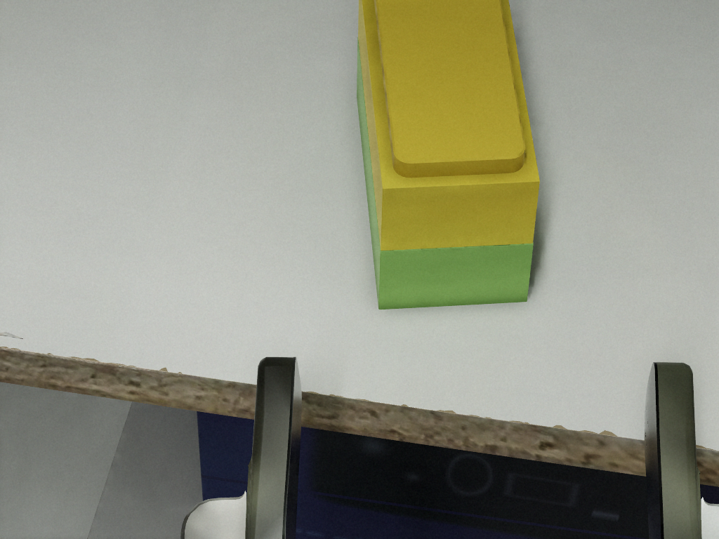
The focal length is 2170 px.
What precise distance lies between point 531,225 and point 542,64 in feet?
0.252

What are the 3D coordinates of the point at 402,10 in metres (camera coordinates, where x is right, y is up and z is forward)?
(0.009, 0.055, 0.461)

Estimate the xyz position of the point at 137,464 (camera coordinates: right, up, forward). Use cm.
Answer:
(-7.3, -6.4, 71.5)

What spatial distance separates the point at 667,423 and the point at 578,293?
8.1 cm

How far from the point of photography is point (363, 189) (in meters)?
0.486

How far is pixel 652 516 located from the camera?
395 millimetres

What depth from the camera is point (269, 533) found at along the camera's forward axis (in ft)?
1.256

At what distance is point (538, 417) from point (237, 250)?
7.8 cm

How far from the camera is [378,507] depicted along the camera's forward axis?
64.4cm

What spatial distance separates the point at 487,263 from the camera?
0.454m

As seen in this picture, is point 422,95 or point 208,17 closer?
point 422,95

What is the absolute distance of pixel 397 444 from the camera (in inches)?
24.35

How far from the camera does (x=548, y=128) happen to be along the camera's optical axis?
1.636 feet

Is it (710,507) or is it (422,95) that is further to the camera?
(422,95)

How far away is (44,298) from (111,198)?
3.1cm

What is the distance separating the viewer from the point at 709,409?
0.447 m

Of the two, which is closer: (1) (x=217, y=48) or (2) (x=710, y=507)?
(2) (x=710, y=507)
